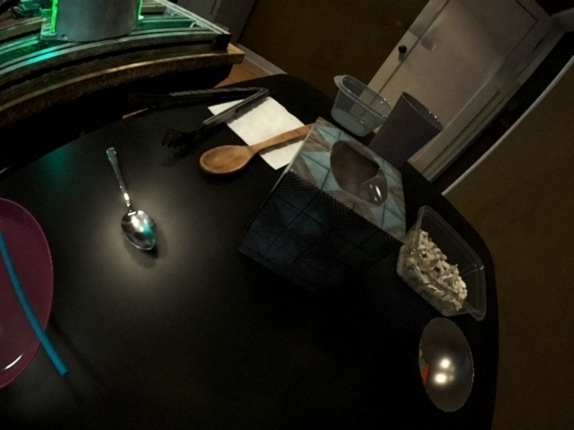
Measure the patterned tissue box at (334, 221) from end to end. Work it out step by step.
Real size ~ 16.3 cm
Edge pixels: (295, 282), (377, 155)
Apparent size = sqrt((377 - 295)**2 + (282 - 155)**2) = 151 px
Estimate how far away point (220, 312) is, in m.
0.238
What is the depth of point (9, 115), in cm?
18.3
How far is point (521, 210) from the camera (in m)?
0.614
